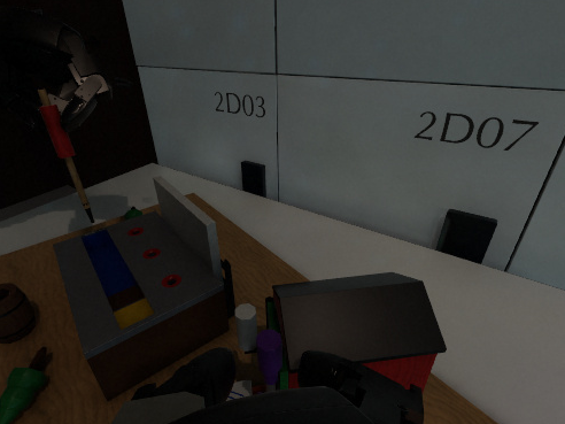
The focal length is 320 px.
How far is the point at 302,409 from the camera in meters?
0.08

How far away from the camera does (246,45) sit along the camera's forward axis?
53.5 centimetres

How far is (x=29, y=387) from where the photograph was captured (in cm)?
26.2

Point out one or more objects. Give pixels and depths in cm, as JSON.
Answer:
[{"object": "peg", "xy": [269, 351], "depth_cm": 17.3}, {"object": "box", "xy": [147, 301], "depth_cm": 29.0}, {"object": "fir", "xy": [18, 392], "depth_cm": 25.6}, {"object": "light grey slab", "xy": [186, 228], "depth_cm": 34.2}]

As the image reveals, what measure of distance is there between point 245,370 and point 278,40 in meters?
0.46

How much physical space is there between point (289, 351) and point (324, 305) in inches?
1.37

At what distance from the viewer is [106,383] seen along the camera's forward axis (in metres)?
0.26

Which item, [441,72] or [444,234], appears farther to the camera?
[444,234]

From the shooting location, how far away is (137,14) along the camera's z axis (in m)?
0.64

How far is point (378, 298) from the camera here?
207mm

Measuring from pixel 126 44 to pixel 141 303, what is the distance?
1470 mm

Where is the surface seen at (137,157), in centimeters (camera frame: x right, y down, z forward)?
(-80.0, -29.5, 172.1)

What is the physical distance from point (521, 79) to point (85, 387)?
0.54 metres

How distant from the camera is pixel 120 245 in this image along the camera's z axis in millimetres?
359

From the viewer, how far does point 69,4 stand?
147.7cm

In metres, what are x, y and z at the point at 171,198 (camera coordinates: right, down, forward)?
(-0.124, -0.015, 0.350)

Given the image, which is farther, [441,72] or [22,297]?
[441,72]

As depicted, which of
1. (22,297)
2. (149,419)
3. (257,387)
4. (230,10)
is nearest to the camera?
(149,419)
